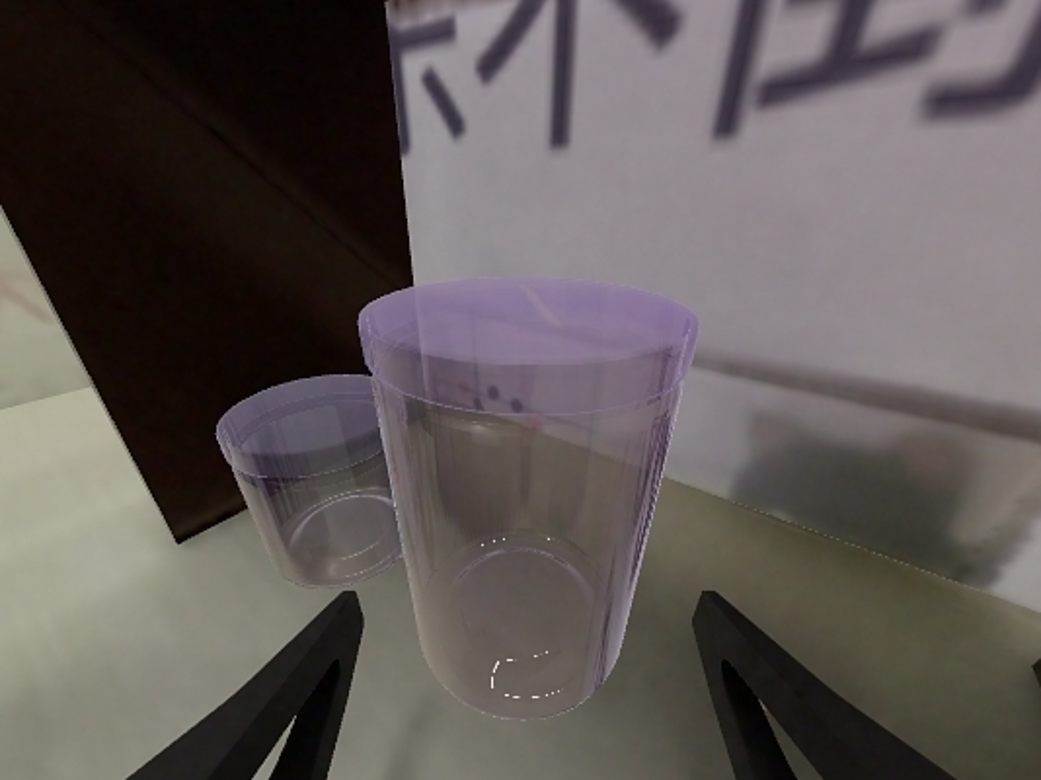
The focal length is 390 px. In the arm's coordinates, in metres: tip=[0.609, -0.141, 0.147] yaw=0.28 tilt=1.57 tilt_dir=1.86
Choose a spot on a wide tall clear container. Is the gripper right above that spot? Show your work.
Wide tall clear container: at (560, 506)
Going straight down, the gripper lands at: (523, 740)
Error right in the image ≈ 0.007 m
Error up in the image ≈ 0.005 m
Image right, in the arm's axes = (cos(yaw), sin(yaw)) = (cos(0.28), sin(0.28)) = (0.961, 0.276)
Image up, in the arm's axes = (-sin(yaw), cos(yaw)) = (-0.276, 0.961)
Move = error right × image right + error up × image up = 0.007 × (0.961, 0.276) + 0.005 × (-0.276, 0.961) = (0.005, 0.007) m
New position = tip + move = (0.609, -0.141) + (0.005, 0.007) = (0.614, -0.134) m
Distance to move = √(0.005² + 0.007²) = 0.009 m
Lined up (within 0.02 m)? 0.009 < 0.02, so yes
